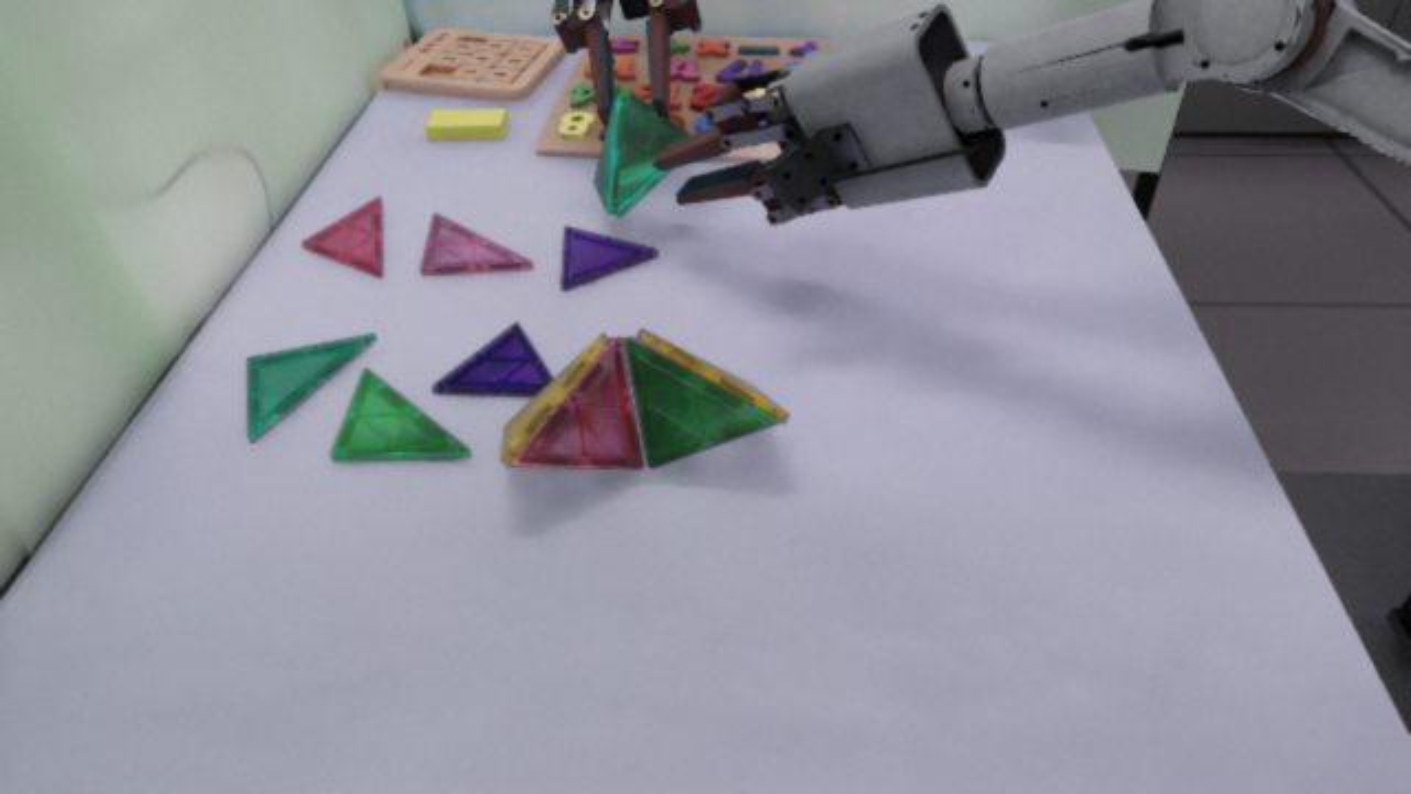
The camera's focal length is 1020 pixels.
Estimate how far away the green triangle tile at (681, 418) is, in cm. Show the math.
True span ≈ 5.1 cm
Edges: (655, 469), (703, 379)
Span in pixels = √((703 − 655)² + (469 − 379)²) = 102 px
Depth = focal length × true span ÷ span in pixels = 1020 × 5.1 ÷ 102 = 51.0 cm
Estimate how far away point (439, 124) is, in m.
0.80
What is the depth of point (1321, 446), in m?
1.60
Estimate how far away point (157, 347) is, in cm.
58.5
